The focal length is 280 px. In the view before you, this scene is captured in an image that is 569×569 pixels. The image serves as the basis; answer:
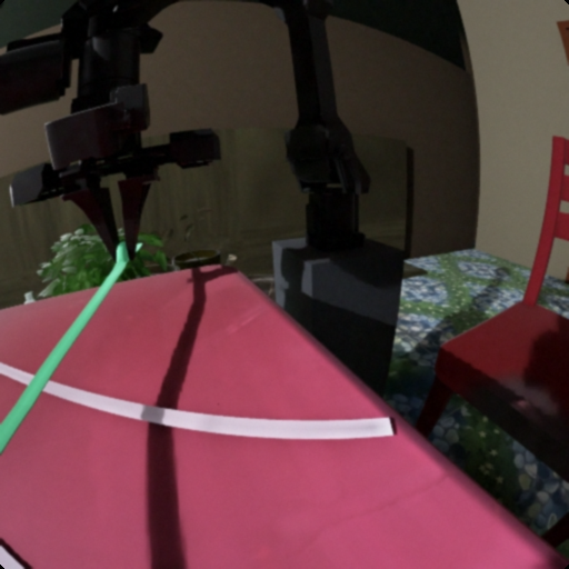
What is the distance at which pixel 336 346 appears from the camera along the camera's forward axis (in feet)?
1.149

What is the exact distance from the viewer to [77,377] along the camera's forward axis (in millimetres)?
119

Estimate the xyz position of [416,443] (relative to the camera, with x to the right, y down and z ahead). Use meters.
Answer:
(0.048, 0.058, 0.081)

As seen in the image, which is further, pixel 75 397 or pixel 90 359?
pixel 90 359

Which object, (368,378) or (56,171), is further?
(368,378)

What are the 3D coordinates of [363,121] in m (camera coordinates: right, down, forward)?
(0.515, -1.056, 1.519)

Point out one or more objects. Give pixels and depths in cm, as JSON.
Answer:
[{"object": "green strip", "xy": [52, 361], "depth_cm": 8.5}]

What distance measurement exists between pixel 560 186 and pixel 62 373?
809mm

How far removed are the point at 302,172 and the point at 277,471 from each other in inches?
12.81

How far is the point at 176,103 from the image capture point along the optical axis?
113.9 centimetres

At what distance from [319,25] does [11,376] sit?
0.467 metres

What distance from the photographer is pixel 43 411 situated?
3.54 inches

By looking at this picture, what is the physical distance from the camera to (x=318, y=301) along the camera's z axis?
12.48 inches

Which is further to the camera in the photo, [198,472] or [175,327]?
[175,327]

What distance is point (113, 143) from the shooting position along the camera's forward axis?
4.98 inches

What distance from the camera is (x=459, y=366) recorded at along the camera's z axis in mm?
324

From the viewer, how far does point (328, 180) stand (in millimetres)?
319

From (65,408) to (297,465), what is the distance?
0.114 m
